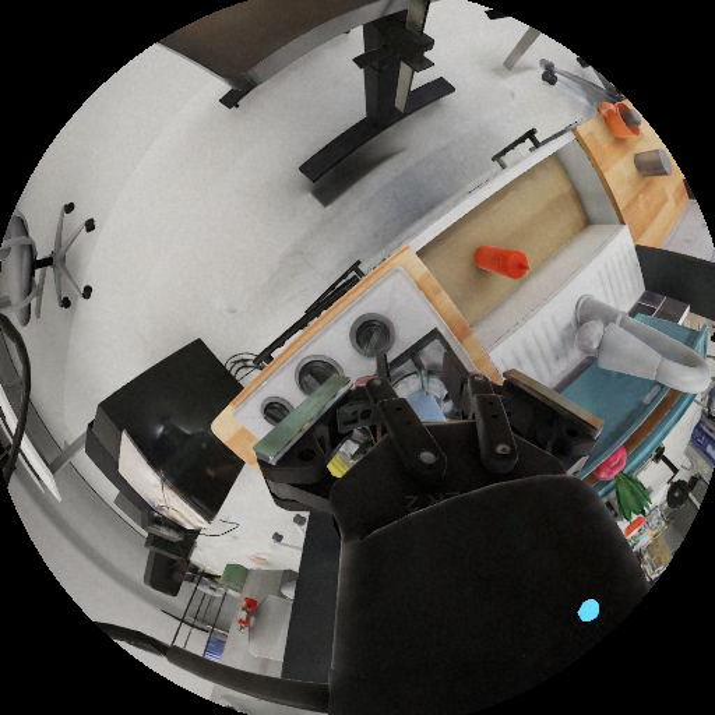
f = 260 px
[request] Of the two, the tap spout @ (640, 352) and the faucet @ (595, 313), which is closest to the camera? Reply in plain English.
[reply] The tap spout is closest.
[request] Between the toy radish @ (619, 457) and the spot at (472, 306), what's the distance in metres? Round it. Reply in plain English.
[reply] The distance is about 0.29 m.
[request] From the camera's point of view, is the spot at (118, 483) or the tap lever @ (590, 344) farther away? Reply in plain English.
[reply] The spot at (118, 483) lies farther out.
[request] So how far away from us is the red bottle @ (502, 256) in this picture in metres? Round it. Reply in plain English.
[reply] I'd estimate 0.24 m.
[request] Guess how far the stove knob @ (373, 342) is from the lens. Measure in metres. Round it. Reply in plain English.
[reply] About 0.25 m.
